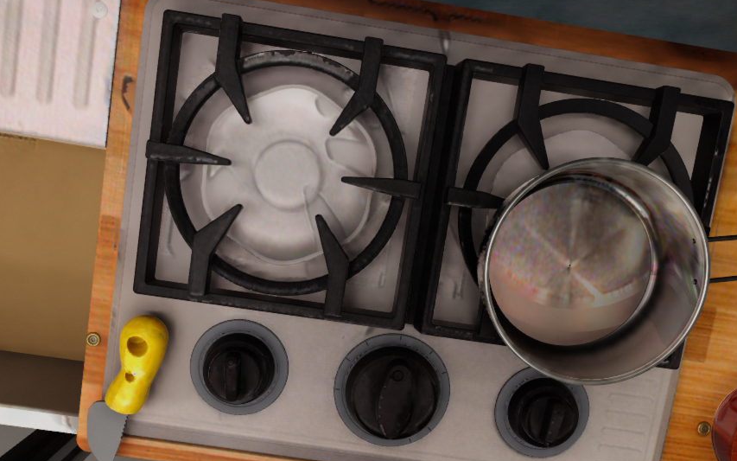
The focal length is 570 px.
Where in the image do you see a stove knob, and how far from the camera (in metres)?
(402, 393), 0.282 metres

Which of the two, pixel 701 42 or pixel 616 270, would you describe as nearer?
pixel 701 42

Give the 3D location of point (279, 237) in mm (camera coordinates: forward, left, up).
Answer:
(288, 45, -4)

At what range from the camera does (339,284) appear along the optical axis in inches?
10.85

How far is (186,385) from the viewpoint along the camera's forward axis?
0.297m

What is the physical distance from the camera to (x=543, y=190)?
0.275 metres

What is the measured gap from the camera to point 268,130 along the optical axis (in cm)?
28.5

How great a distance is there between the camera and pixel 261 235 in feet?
0.943

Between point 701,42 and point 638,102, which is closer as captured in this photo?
point 701,42

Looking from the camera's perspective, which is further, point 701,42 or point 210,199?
point 210,199

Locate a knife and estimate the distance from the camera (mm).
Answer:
(104, 425), 288 mm

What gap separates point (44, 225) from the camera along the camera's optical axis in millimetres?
387

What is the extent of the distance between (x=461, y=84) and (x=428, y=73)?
0.86 inches

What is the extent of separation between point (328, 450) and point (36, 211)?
0.258 meters

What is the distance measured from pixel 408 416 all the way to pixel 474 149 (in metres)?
0.140

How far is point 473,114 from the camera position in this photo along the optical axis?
0.968 feet

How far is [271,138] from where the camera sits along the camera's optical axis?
28.5 cm

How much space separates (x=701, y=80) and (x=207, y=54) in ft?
0.825

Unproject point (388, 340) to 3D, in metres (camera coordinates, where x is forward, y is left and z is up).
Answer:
(0.299, -0.010, -0.058)
